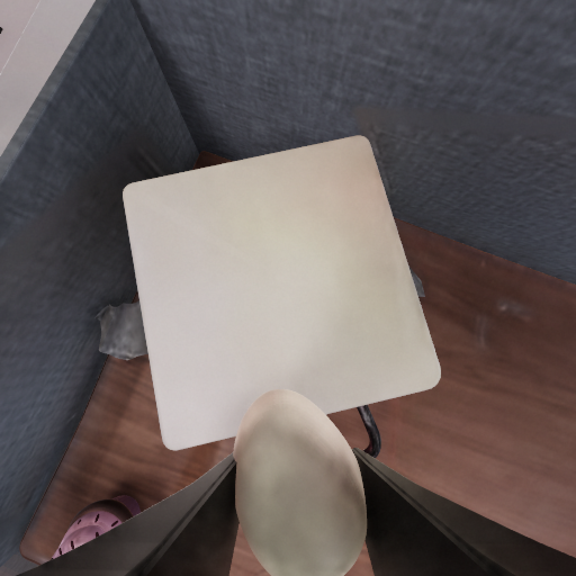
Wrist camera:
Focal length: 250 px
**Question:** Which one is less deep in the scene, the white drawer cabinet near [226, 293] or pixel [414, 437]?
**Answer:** The white drawer cabinet near [226, 293]

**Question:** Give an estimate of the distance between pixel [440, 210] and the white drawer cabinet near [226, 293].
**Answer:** Approx. 8.3 inches

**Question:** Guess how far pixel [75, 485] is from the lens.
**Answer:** Approx. 8.2 inches

